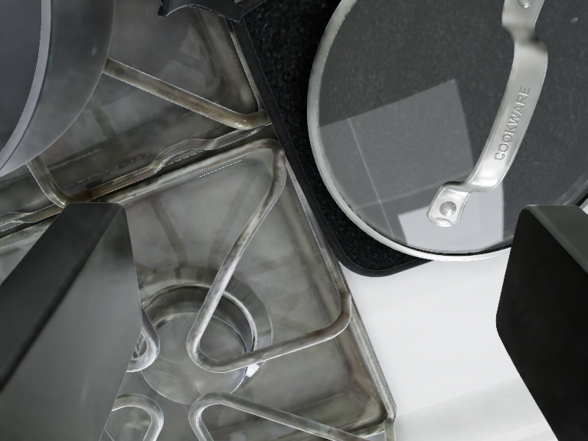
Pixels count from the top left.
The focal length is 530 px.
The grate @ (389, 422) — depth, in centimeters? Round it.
Approximately 35 cm.
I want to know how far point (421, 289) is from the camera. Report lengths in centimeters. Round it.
32 cm, roughly.
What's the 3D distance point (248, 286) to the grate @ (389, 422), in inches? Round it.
My estimate is 5 in.
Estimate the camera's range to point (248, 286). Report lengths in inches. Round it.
That's 13 in.
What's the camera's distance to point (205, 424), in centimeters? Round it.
Maybe 38 cm.
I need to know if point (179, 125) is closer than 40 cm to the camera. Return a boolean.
True
